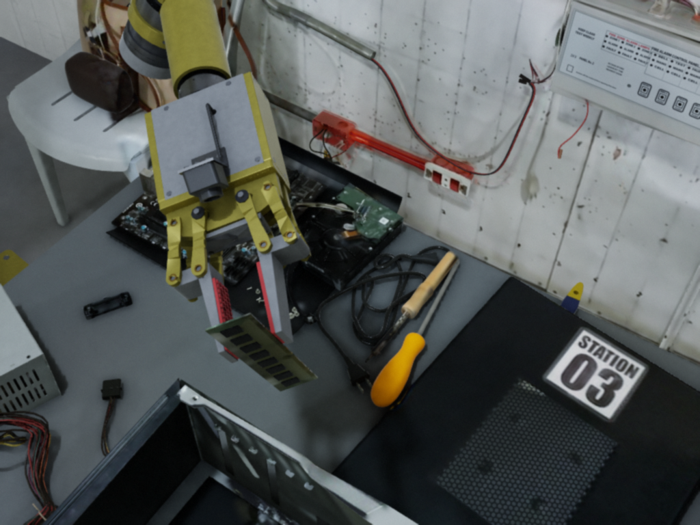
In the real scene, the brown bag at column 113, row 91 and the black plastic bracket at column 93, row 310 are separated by 0.815 m, point to point.
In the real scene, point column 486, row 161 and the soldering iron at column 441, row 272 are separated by 0.827 m, point to point.
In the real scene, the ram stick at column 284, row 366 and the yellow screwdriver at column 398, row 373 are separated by 0.385 m, point to point.
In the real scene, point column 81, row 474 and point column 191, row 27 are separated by 0.514 m, point to point.
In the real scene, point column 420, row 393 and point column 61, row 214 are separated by 1.432 m, point to point.
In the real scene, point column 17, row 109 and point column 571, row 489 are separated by 1.438 m, point to point.
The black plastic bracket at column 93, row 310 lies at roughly 1.041 m from the camera.
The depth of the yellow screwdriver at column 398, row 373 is 0.955 m.
